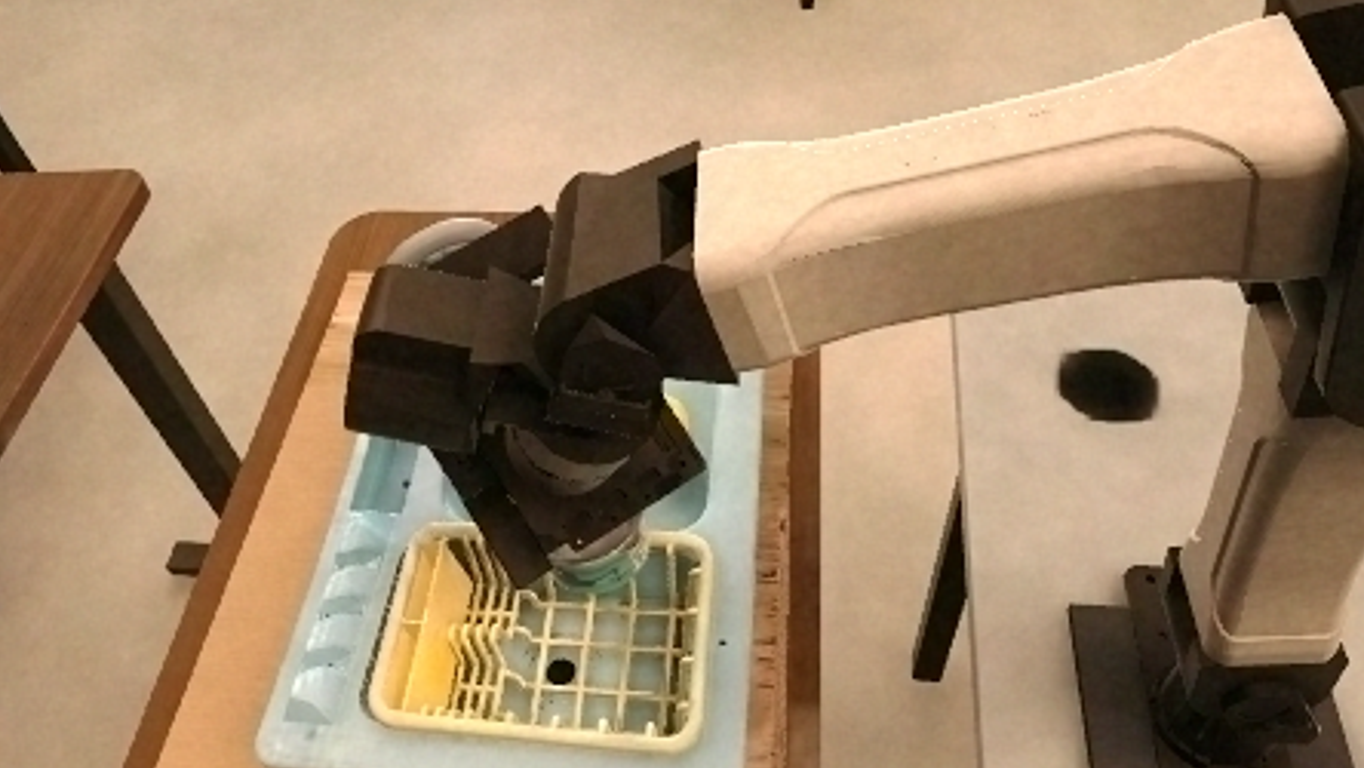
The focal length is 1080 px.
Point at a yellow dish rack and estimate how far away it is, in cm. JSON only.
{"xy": [431, 658], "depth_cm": 61.9}
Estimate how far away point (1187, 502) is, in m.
0.733
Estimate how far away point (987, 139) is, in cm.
32.7
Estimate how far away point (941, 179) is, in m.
0.326
